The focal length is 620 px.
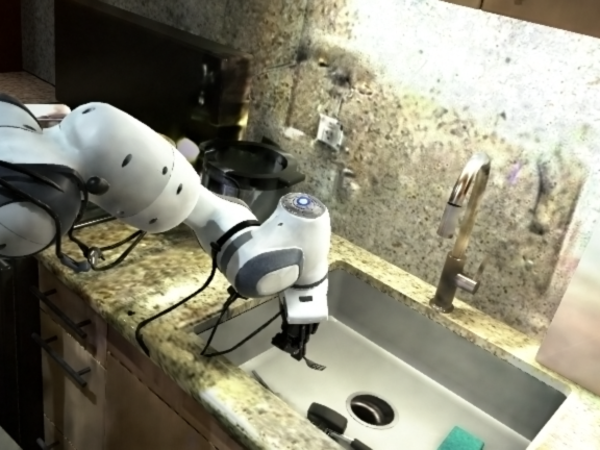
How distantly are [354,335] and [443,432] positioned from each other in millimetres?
298

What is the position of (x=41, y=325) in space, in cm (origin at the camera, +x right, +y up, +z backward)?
(-55.8, -21.7, -132.8)

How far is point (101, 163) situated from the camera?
0.650m

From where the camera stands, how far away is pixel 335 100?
4.581 ft

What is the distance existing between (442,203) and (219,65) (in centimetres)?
60.5

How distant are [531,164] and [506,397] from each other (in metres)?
0.441

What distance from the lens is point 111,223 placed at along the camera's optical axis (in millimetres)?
1355

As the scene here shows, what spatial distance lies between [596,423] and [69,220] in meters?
0.889

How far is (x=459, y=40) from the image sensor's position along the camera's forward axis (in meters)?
1.179

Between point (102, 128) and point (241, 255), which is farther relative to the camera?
point (241, 255)

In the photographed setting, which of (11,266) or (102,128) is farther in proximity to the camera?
(11,266)

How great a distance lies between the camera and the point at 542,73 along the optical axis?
1098 mm

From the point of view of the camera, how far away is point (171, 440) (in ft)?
3.533

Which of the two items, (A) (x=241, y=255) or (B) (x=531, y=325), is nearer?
(A) (x=241, y=255)

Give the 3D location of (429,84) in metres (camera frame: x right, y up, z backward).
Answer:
(0.255, 0.276, -1.240)

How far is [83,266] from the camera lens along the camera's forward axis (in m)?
0.654

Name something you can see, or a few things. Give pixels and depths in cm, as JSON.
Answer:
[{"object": "drawer", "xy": [81, 383], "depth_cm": 117.9}]

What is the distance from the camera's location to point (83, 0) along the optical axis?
5.965 feet
